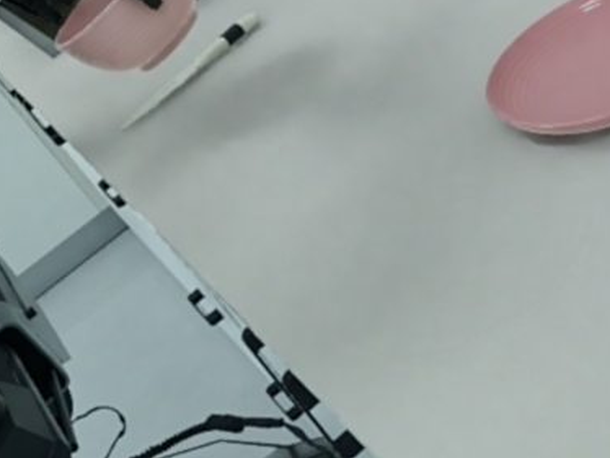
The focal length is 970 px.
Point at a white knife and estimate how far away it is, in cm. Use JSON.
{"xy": [234, 35], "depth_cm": 106.9}
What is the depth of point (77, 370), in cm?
238.1
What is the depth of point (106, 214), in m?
2.84
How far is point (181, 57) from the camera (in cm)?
113.5
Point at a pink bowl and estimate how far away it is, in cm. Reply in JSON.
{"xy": [110, 13], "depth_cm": 82.5}
